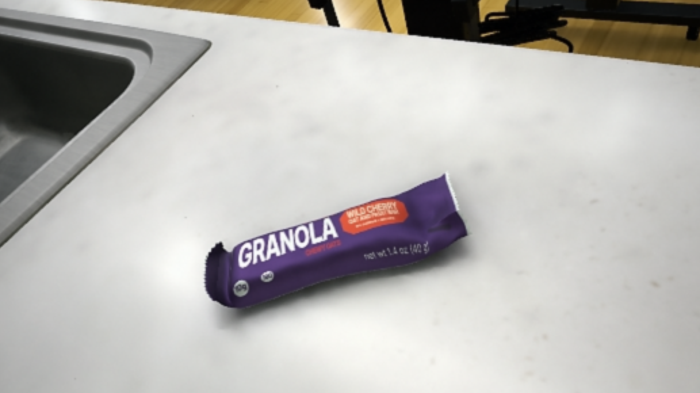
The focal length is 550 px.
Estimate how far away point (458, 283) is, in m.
0.277
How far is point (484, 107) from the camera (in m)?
0.354
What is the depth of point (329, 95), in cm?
40.3
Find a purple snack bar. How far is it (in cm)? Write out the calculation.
Location: (263, 274)
Edges: (204, 287), (457, 208)
Size in pixels = sqrt((457 - 204)**2 + (287 - 208)**2) = 265 px
Physical size ~ 13.9 cm
Depth = focal length * physical size / size in pixels = 550 * 13.9 / 265 = 28.8 cm
